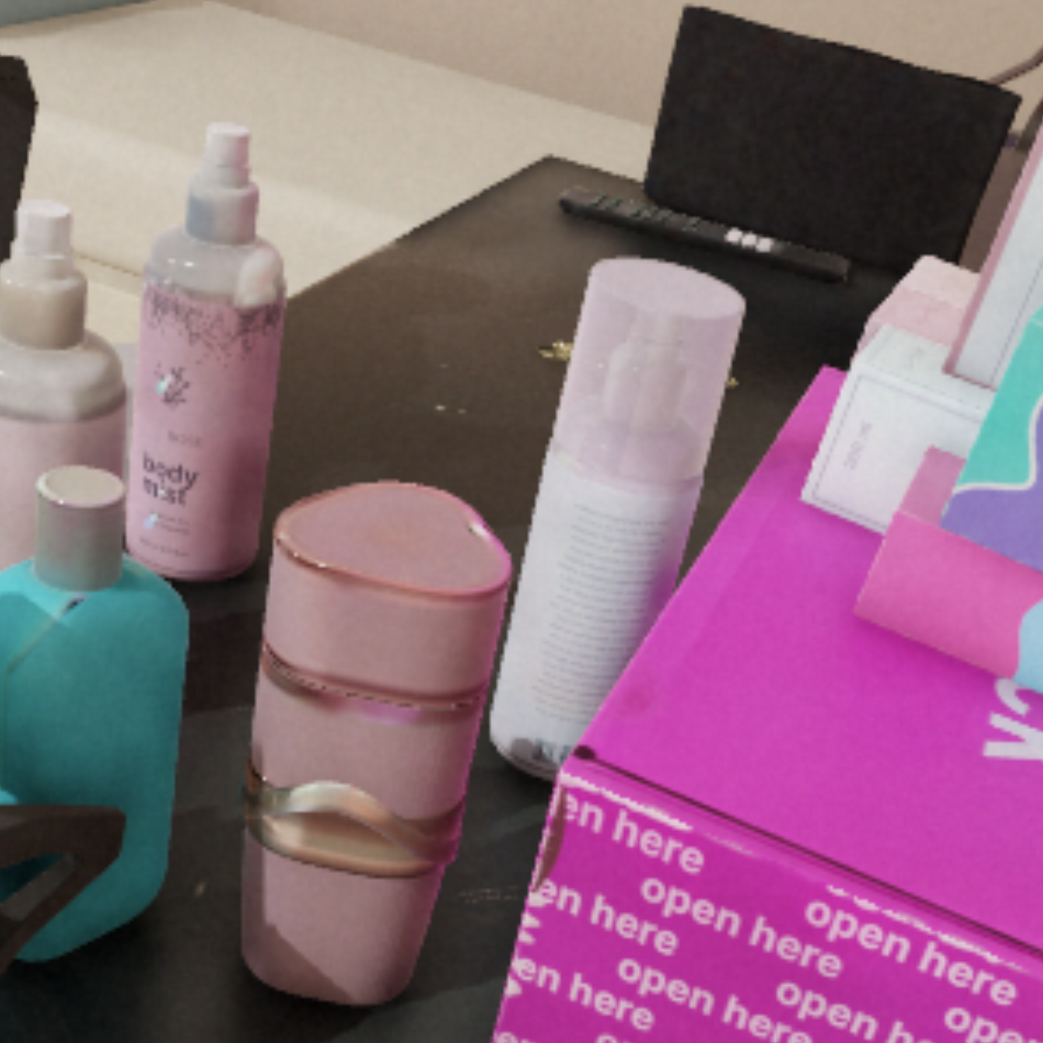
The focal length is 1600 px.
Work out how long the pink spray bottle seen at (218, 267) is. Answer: 171 mm
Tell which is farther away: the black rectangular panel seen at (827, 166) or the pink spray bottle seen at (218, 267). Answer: The black rectangular panel
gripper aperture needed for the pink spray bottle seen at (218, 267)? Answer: 51 mm
